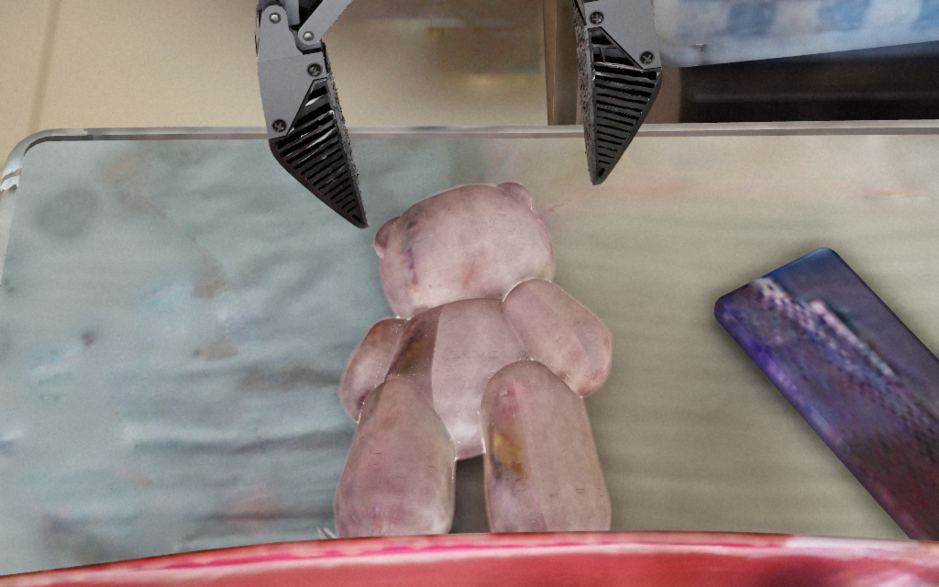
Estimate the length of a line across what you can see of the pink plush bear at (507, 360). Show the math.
True span ≈ 10.0 cm
Endpoints: (346, 359), (612, 361)
Span in pixels = sqrt((612 - 346)^2 + (361 - 359)^2) = 266 px
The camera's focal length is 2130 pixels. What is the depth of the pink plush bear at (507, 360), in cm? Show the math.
Depth = focal length * true span / span in pixels = 2130 * 10.0 / 266 = 80.1 cm
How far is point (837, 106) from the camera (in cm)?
92.8
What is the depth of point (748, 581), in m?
0.620
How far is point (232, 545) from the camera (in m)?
0.755
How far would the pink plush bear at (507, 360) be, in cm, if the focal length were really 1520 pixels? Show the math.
Depth = focal length * true span / span in pixels = 1520 * 10.0 / 266 = 57.1 cm
